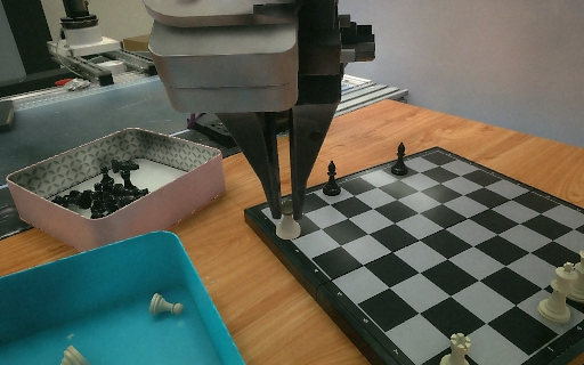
> For the log: distance between the surface at (171, 112) and the white pawn located at (283, 232)?
A: 561mm
B: 814mm
A: 561mm
> At what distance from the camera does the white pawn located at (283, 232) appear?
A: 276mm
B: 558mm
C: 137mm
A: 276mm
> Determine the distance from the surface at (350, 184) to the black bishop located at (400, 168).
A: 99mm
B: 154mm
C: 63mm
D: 239mm
C: 63mm
> How far does the camera sit from the black bishop located at (400, 168)?
A: 973mm
B: 1927mm
C: 491mm
D: 248mm
C: 491mm
> I'd like to know which is nearer the camera: the surface at (204, 119) or the surface at (111, 192).
A: the surface at (204, 119)
B: the surface at (111, 192)
B: the surface at (111, 192)
> Pick the farther one: the surface at (350, 184) or the surface at (171, 112).
A: the surface at (171, 112)
B: the surface at (350, 184)
A: the surface at (171, 112)
